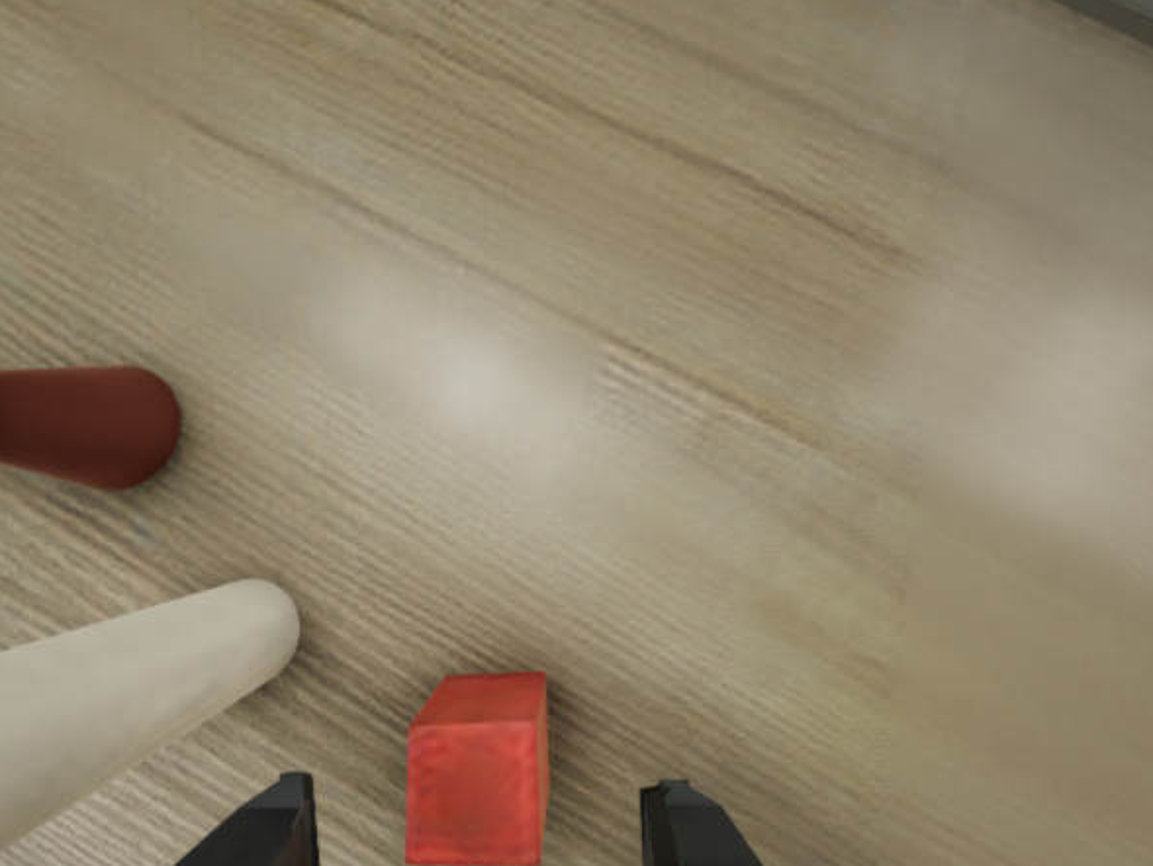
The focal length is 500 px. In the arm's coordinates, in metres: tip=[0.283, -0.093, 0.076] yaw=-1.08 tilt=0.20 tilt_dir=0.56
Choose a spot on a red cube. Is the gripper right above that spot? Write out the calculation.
Red cube: at (478, 731)
Going straight down, the gripper lands at: (512, 737)
Offset right in the image ≈ -0.008 m
Offset up in the image ≈ 0.002 m
Image right, in the arm's axes = (cos(yaw), sin(yaw)) = (cos(-1.08), sin(-1.08)) = (0.471, -0.882)
Image up, in the arm's axes = (-sin(yaw), cos(yaw)) = (0.882, 0.471)
Move = offset right × image right + offset up × image up = -0.008 × (0.471, -0.882) + 0.002 × (0.882, 0.471) = (-0.002, 0.008) m
New position = tip + move = (0.283, -0.093) + (-0.002, 0.008) = (0.281, -0.085) m
Length of the move = √((-0.002)² + 0.008²) = 0.008 m
Lined up (within 0.02 m)? 0.008 < 0.02, so yes
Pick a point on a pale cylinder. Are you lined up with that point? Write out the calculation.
Pale cylinder: at (112, 698)
Going straight down, the gripper lands at: (512, 737)
Offset right in the image ≈ -0.067 m
Offset up in the image ≈ 0.019 m
Image right, in the arm's axes = (cos(yaw), sin(yaw)) = (cos(-1.08), sin(-1.08)) = (0.471, -0.882)
Image up, in the arm's axes = (-sin(yaw), cos(yaw)) = (0.882, 0.471)
Move = offset right × image right + offset up × image up = -0.067 × (0.471, -0.882) + 0.019 × (0.882, 0.471) = (-0.015, 0.068) m
New position = tip + move = (0.283, -0.093) + (-0.015, 0.068) = (0.268, -0.025) m
Length of the move = √((-0.015)² + 0.068²) = 0.070 m
Lined up (within 0.02 m)? 0.070 ≥ 0.02, so no
